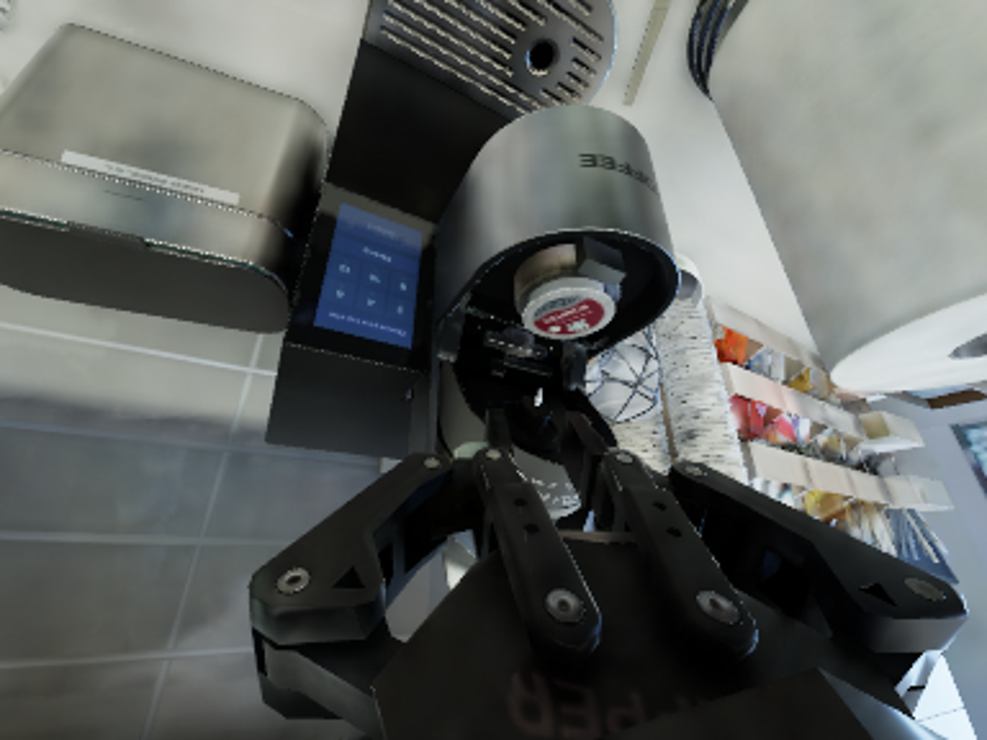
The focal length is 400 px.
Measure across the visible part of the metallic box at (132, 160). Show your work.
Real span ≈ 24.6 cm
Edge pixels: (85, 303), (168, 54)
Apparent span = √((168 − 85)² + (303 − 54)²) = 262 px
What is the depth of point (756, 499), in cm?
10.5
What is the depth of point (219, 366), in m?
0.522
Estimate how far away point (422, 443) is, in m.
0.227
